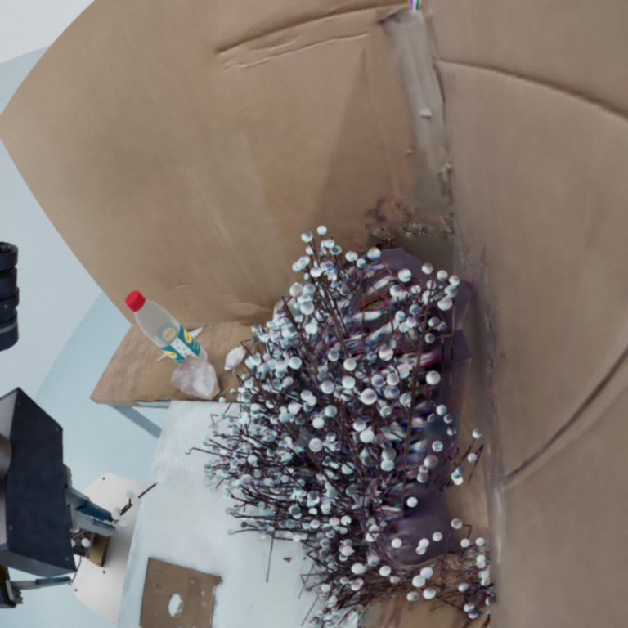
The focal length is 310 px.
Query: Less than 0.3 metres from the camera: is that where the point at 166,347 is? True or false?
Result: false
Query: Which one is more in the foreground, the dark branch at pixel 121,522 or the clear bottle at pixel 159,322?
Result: dark branch
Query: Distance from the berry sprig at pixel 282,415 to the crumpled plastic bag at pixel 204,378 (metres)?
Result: 0.316
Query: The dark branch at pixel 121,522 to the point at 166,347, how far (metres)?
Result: 0.373
